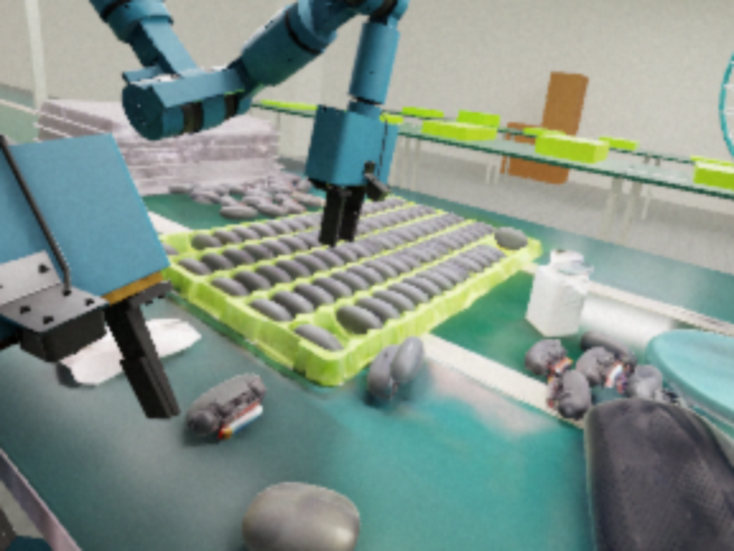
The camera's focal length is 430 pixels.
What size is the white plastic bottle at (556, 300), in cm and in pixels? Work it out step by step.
True size ≈ 11.5 cm
Edges: (547, 336), (569, 250)
Apparent size = sqrt((569 - 547)^2 + (336 - 250)^2) = 89 px
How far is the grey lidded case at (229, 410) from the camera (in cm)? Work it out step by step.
True size ≈ 3.9 cm
Edges: (213, 388), (242, 429)
Apparent size = sqrt((242 - 213)^2 + (429 - 388)^2) = 50 px
Depth = focal length * true size / apparent size = 430 * 3.9 / 50 = 33.5 cm
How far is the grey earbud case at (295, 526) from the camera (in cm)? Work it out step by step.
True size ≈ 6.7 cm
Edges: (242, 526), (358, 526)
Apparent size = 358 - 242 = 116 px
Depth = focal length * true size / apparent size = 430 * 6.7 / 116 = 24.8 cm
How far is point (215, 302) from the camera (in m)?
0.491
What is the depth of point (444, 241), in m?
0.768
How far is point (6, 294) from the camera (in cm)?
19.1
